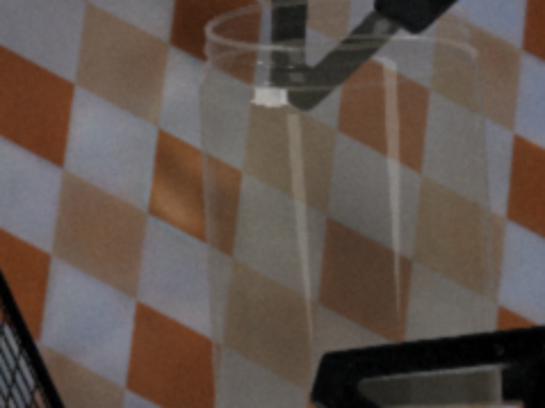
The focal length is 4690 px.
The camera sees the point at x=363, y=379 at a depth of 1.27 metres.
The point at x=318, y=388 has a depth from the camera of 1.27 metres.
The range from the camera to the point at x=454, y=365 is 1.26 metres.
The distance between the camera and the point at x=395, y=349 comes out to 1.27 metres.
